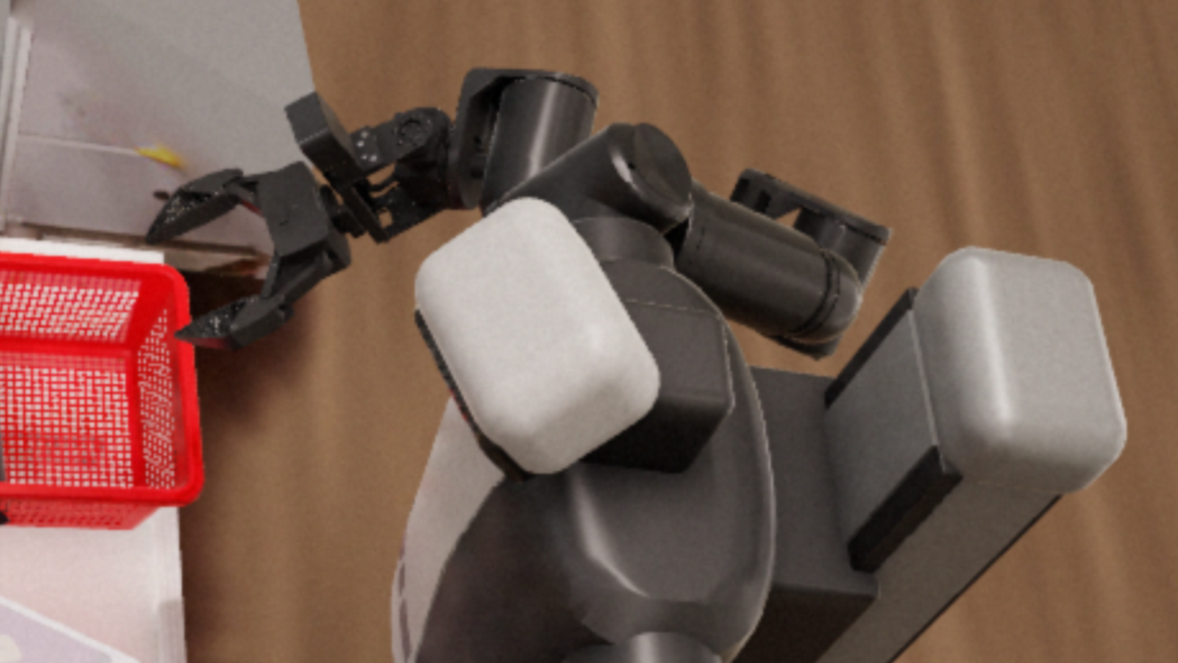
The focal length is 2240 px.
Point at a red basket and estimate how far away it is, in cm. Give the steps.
Pixel: (165, 290)
Edge pixels: (13, 526), (26, 253)
Span in pixels = √((26 - 13)² + (526 - 253)²) = 273 px
True span ≈ 24.2 cm
Distance from the camera = focal length × true span / span in pixels = 2240 × 24.2 / 273 = 198.6 cm
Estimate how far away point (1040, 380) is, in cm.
137.3
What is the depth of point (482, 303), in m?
1.335
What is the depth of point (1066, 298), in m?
1.418
